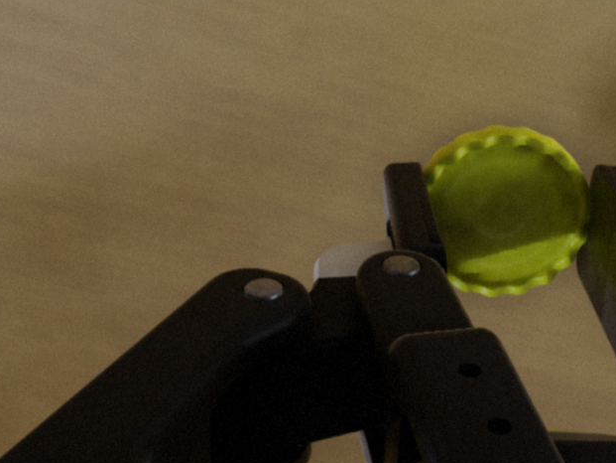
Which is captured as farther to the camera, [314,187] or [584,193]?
[314,187]

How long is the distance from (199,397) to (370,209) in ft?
0.362

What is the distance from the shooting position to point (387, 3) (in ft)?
0.618

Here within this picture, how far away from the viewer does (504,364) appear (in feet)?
0.325

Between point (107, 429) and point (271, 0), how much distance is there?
0.114 meters

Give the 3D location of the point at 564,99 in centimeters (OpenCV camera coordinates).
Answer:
(5.4, -2.7, 19.6)

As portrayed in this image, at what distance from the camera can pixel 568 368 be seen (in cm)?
22.6

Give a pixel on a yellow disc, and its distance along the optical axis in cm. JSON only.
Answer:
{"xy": [516, 220], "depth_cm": 17.0}

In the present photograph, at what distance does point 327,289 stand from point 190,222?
8.5 cm

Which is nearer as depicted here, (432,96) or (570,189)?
(570,189)

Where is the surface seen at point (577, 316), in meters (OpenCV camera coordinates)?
(0.063, 0.020, 0.220)

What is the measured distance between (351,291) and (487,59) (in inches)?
3.19

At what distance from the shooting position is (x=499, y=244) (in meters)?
0.172

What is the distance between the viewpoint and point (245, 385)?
0.121 m

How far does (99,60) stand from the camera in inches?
7.70

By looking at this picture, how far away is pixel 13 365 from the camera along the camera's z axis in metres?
0.231

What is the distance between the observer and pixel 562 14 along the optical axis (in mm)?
188

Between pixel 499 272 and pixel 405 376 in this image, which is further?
pixel 499 272
